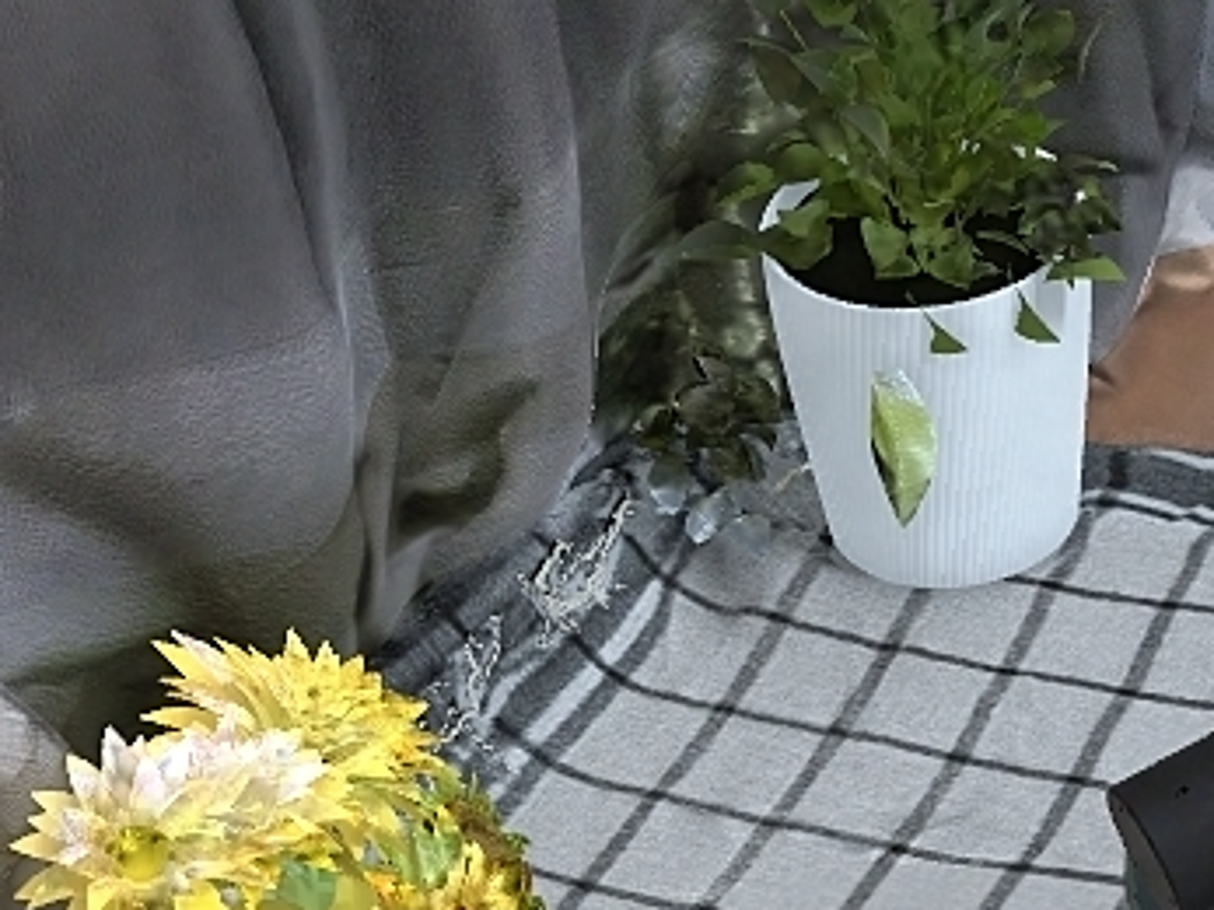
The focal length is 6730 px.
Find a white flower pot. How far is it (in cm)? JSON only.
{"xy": [963, 330], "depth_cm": 285.0}
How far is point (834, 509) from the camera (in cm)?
295.6
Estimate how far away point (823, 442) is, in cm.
292.3
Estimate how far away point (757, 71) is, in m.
2.907
